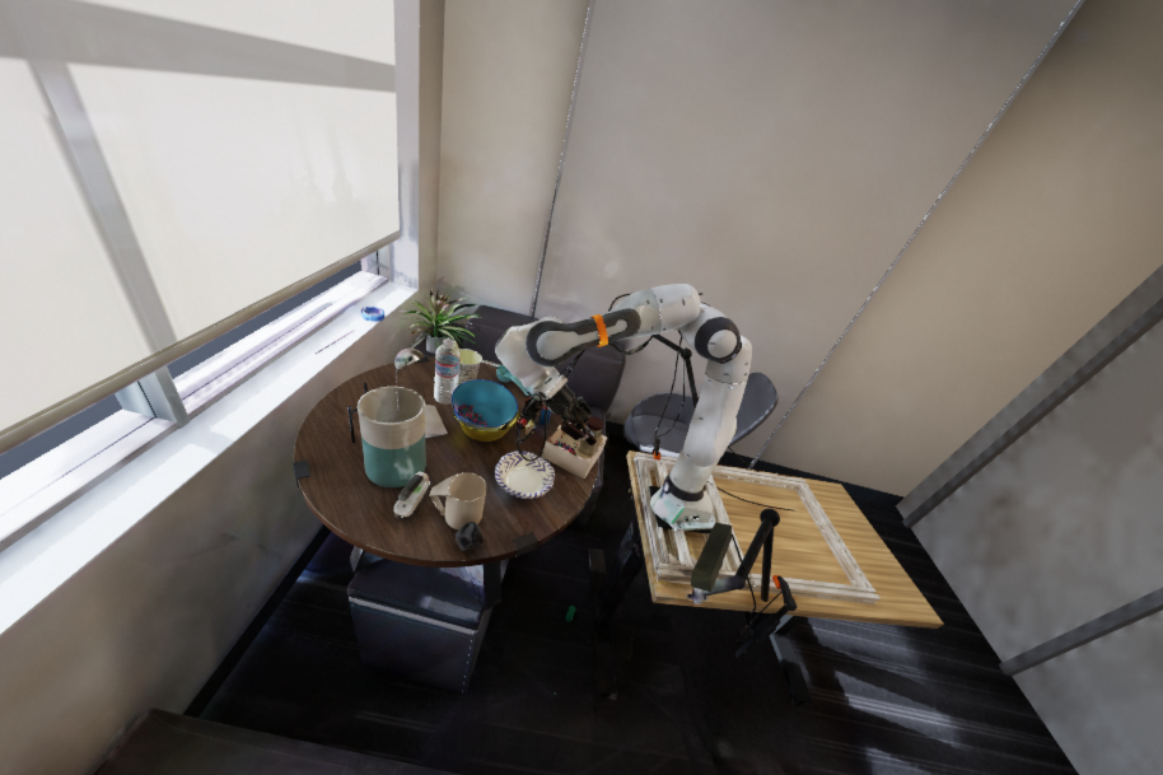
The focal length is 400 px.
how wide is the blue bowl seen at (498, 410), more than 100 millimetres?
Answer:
Yep
